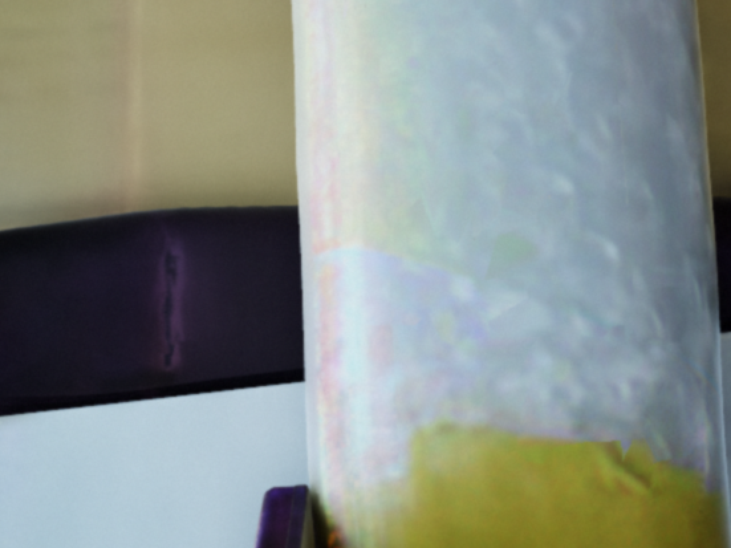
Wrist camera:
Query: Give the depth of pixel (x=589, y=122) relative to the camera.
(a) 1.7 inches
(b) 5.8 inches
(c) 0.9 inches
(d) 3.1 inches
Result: b
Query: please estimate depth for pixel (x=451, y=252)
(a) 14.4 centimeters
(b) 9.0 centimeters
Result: a
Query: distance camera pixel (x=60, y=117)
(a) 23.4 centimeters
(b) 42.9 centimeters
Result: a
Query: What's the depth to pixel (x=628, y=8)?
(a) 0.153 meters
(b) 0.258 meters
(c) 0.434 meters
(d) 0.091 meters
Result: a
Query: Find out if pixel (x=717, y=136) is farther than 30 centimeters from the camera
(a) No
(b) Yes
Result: a
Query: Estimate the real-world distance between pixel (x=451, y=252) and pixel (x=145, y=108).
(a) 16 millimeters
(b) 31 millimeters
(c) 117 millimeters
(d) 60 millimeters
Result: c
